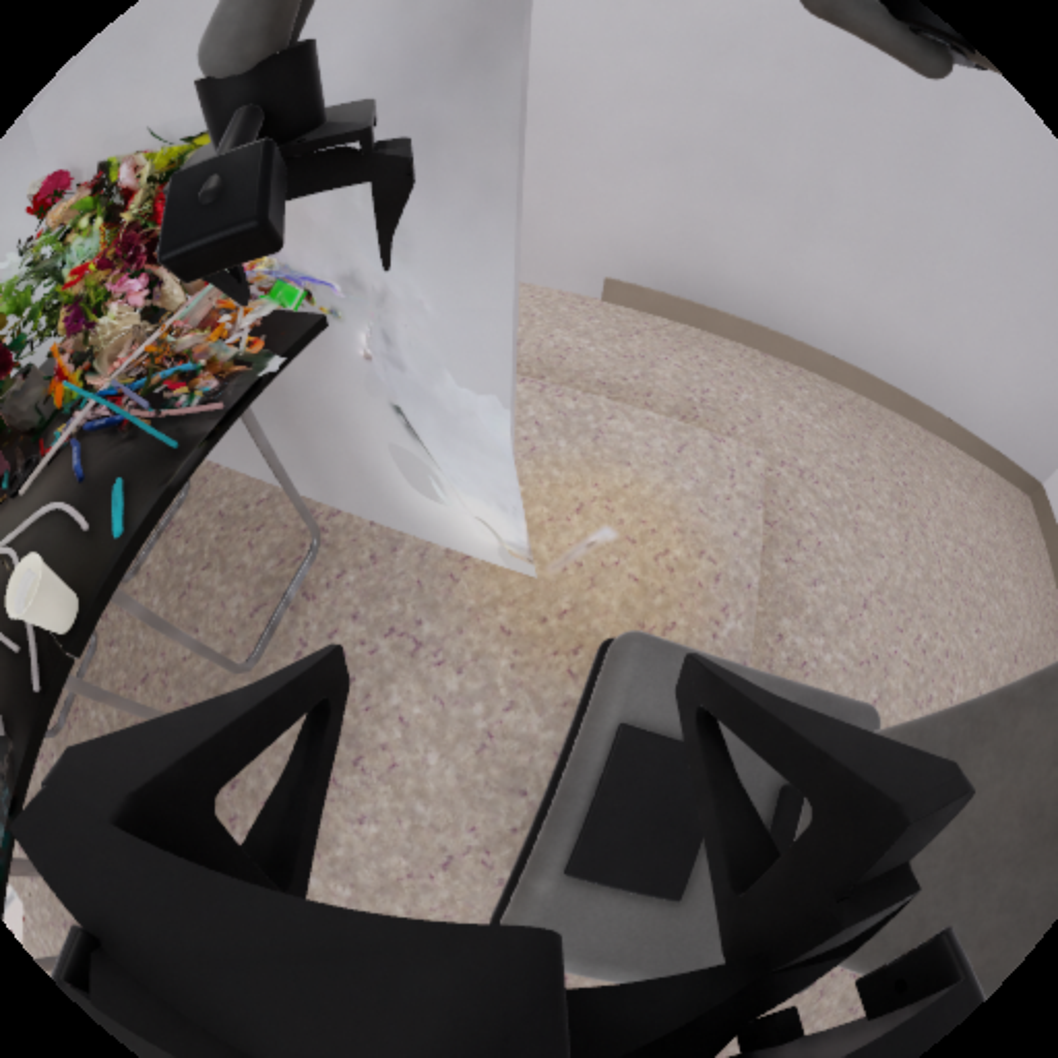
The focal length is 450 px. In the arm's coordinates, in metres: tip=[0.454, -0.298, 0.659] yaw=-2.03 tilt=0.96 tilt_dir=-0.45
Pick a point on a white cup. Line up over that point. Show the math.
White cup: at (25, 598)
Spot straight below the gripper: (509, 760)
Error right in the image ≈ -0.412 m
Error up in the image ≈ 0.027 m
Image right, in the arm's axes = (cos(yaw), sin(yaw)) = (cos(-2.03), sin(-2.03)) = (-0.443, -0.896)
Image up, in the arm's axes = (-sin(yaw), cos(yaw)) = (0.896, -0.443)
Move = error right * image right + error up * image up = -0.412 * (-0.443, -0.896) + 0.027 * (0.896, -0.443) = (0.207, 0.357) m
Goal = tip + move = (0.454, -0.298) + (0.207, 0.357) = (0.661, 0.059) m
Distance to move = sqrt(0.207^2 + 0.357^2) = 0.413 m
Lined up already (within 0.02 m)? 0.413 >= 0.02, so no
